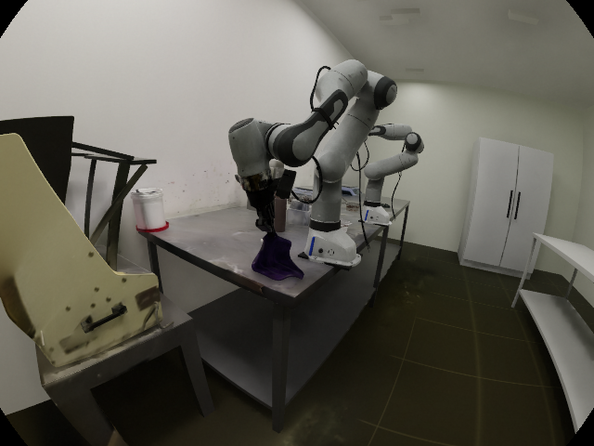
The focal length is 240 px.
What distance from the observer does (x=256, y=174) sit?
0.587 metres

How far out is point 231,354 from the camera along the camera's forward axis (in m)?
1.139

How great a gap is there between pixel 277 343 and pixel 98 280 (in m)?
0.577

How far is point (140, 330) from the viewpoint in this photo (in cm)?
62.5

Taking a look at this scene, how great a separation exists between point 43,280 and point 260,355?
1.085 meters

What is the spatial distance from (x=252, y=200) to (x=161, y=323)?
22.34 inches

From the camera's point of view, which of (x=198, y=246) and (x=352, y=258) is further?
(x=198, y=246)

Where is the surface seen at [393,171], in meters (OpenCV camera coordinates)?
(0.602, -0.323, 1.406)

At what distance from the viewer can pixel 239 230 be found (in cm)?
116.6

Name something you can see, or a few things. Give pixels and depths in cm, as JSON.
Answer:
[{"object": "purple cloth", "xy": [277, 256], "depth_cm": 76.4}, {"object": "white plastic bucket", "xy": [146, 217], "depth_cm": 100.3}]

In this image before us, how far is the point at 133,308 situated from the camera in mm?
601

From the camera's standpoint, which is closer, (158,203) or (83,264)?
(83,264)

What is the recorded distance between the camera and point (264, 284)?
661mm

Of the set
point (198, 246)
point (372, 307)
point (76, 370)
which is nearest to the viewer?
point (76, 370)

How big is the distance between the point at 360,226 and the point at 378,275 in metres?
0.761

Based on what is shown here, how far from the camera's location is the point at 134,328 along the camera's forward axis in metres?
0.604

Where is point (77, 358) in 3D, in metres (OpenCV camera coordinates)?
(-0.653, 0.402, 0.420)

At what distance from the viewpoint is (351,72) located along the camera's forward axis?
0.582 m
